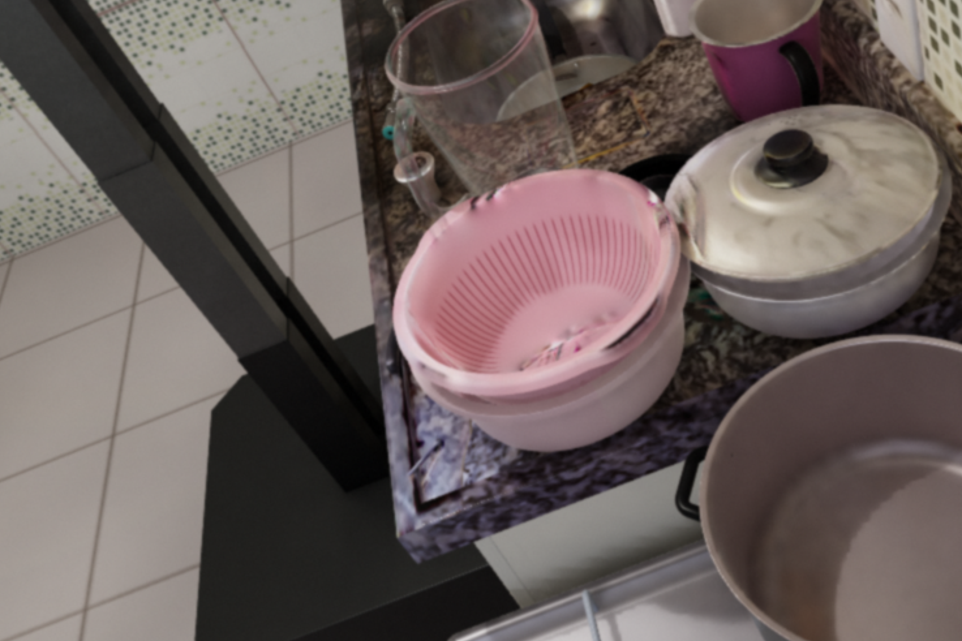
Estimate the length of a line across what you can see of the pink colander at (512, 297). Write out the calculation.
True span ≈ 22.5 cm
Edges: (398, 343), (677, 231)
Apparent span = √((677 − 398)² + (343 − 231)²) = 301 px
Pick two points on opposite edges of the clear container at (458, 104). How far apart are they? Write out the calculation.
True span ≈ 14.0 cm
Edges: (395, 122), (555, 77)
Apparent span = √((555 − 395)² + (122 − 77)²) = 166 px
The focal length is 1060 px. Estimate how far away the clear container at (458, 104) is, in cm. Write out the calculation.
Distance = focal length × true span ÷ apparent span = 1060 × 14.0 ÷ 166 = 89.4 cm
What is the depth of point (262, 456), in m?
1.869
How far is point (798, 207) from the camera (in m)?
0.780
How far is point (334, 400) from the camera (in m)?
1.614
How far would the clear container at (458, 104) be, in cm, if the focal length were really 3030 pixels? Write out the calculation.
Distance = focal length × true span ÷ apparent span = 3030 × 14.0 ÷ 166 = 255.5 cm
